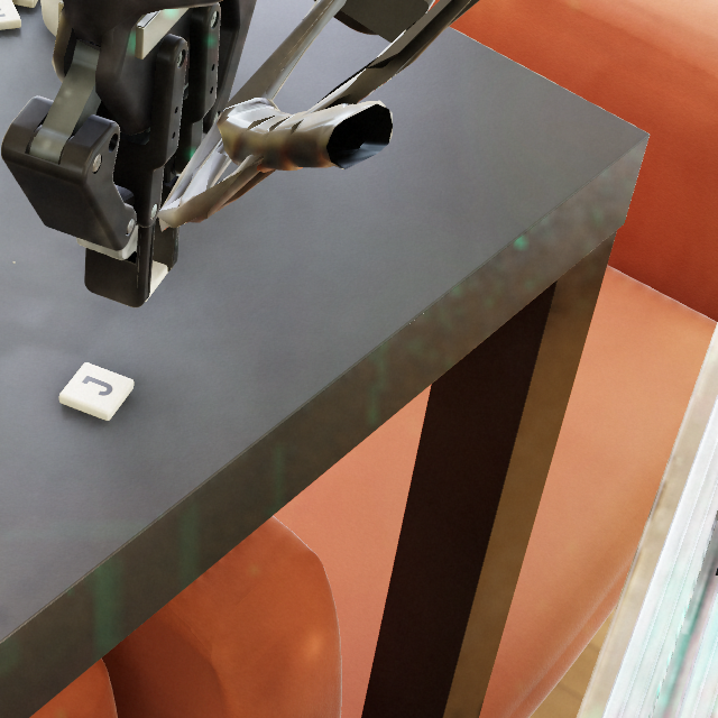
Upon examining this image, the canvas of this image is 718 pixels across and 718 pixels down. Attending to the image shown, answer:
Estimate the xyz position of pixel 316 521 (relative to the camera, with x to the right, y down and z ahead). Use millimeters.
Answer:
(-27, 105, 1186)

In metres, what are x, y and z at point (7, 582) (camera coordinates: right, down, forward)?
(-0.106, 0.068, 0.551)

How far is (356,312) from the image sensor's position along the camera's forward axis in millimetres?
662

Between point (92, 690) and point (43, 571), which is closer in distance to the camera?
point (43, 571)

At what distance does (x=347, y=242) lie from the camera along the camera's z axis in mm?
691

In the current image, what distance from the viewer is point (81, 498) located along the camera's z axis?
1.903 feet

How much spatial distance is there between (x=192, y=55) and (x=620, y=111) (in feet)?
2.718

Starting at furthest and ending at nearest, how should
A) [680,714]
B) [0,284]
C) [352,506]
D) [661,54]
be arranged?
[661,54]
[352,506]
[0,284]
[680,714]

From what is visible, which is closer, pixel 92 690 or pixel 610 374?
pixel 92 690

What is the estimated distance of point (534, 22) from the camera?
53.18 inches

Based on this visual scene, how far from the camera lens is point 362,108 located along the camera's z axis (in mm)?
262

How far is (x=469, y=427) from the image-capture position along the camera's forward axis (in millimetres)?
854

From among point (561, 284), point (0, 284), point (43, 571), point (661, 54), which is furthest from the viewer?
point (661, 54)

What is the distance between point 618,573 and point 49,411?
702 mm

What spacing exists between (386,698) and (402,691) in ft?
0.054

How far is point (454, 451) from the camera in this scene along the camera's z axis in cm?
86.9

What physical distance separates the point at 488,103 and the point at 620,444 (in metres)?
0.551

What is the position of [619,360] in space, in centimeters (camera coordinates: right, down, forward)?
(19.2, 0.1, 134.1)

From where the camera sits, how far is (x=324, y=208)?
705mm

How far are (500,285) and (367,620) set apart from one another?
0.463 meters

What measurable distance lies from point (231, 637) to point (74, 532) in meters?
0.268

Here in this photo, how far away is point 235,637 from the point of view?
0.827 meters

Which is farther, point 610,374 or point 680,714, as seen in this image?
point 610,374
